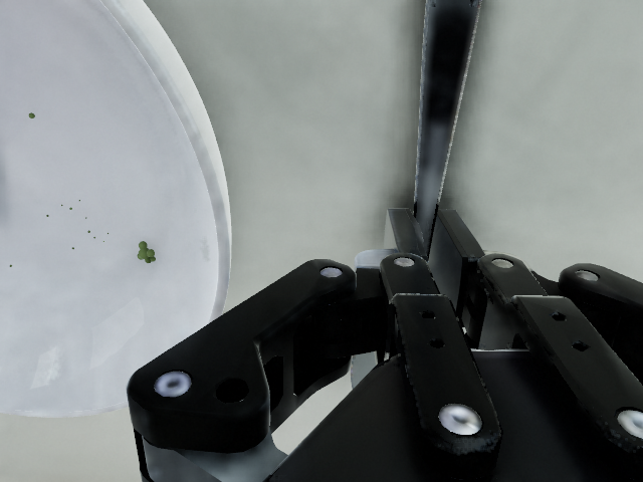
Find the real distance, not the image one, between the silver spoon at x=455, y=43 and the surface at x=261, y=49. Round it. 5 cm.
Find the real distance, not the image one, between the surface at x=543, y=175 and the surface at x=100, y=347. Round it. 16 cm.
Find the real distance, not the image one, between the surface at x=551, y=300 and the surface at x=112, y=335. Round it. 15 cm.
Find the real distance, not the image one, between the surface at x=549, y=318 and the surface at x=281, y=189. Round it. 10 cm.
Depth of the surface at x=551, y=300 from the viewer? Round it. 10 cm.
